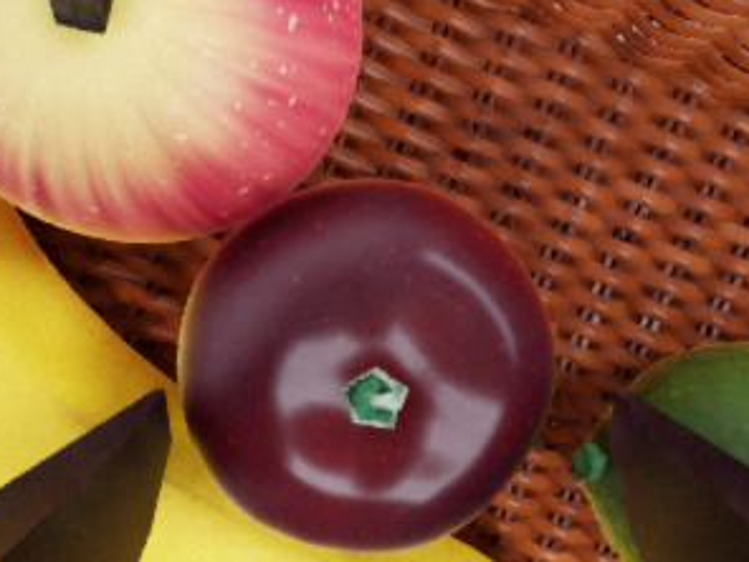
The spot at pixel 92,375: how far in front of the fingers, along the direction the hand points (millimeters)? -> 20 millimeters
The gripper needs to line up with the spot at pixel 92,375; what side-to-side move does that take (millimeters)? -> 56 millimeters to the left
